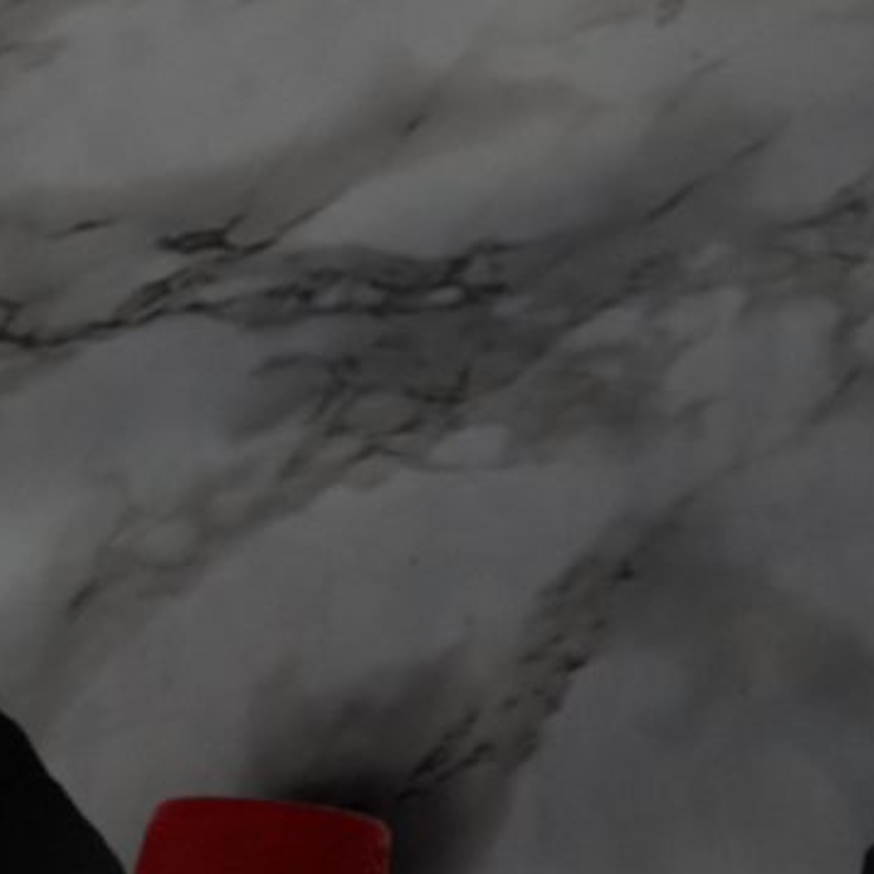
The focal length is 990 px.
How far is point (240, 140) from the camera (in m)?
0.206
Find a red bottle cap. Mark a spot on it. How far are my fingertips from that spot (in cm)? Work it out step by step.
Where the fingertips would meet: at (486, 831), depth ≈ 7.8 cm
Red bottle cap: at (184, 860), depth ≈ 11.7 cm
Forward = object depth - fingertip depth = 11.7 - 7.8 = 3.9 cm
Right of the fingertips ≈ -3.6 cm
Down from the fingertips ≈ 2.4 cm
Distance = √(forward² + right² + down²) = √(3.9² + (-3.6)² + 2.4²) = 5.8 cm
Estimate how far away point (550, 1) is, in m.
0.206
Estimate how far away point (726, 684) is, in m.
0.144
